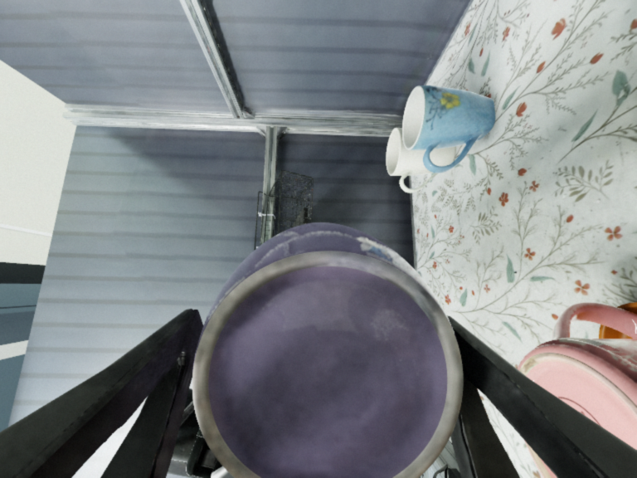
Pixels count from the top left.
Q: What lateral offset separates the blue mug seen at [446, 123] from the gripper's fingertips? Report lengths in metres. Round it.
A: 0.17 m to the right
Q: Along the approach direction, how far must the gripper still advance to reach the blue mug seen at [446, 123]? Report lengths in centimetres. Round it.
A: 30 cm
